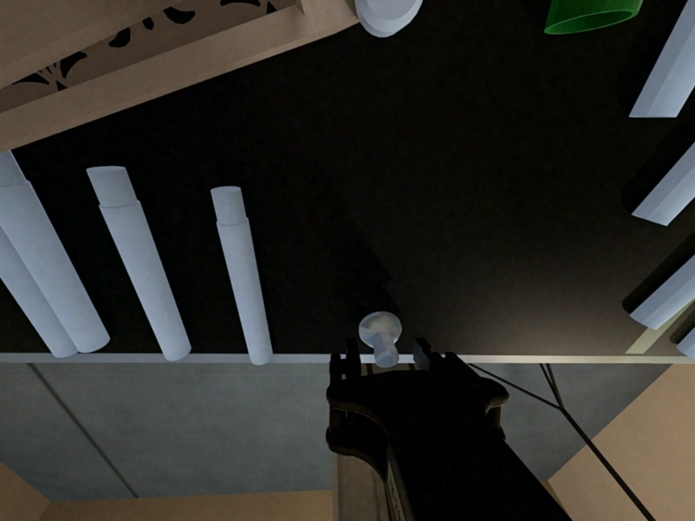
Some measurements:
- range to the white rod at (46, 253): 0.144 meters
- the surface at (402, 25) vs the surface at (342, 404) nearer camera: the surface at (402, 25)
- extra camera distance the surface at (691, 268) compared to the surface at (452, 432): 0.092 meters
- the surface at (99, 67) depth: 0.114 meters
- the surface at (34, 117) depth estimate: 0.090 meters
